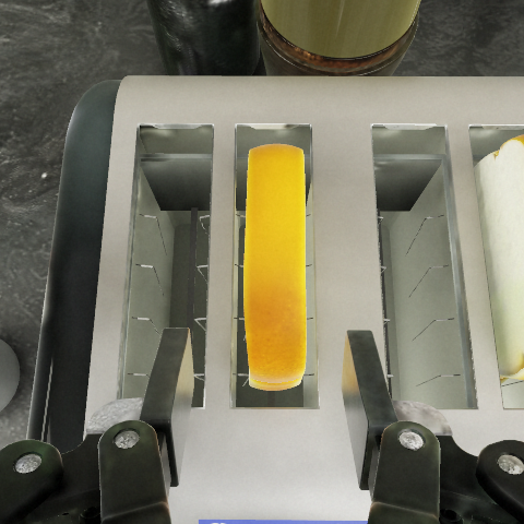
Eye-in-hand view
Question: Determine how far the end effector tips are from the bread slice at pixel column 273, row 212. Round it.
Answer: About 0.05 meters

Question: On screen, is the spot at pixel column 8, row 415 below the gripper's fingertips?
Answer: Yes

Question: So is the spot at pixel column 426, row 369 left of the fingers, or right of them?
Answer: Right

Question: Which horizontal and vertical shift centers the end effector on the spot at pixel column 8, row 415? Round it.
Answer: 0.19 meters left, then 0.19 meters down

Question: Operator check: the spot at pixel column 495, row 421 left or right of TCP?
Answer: Right

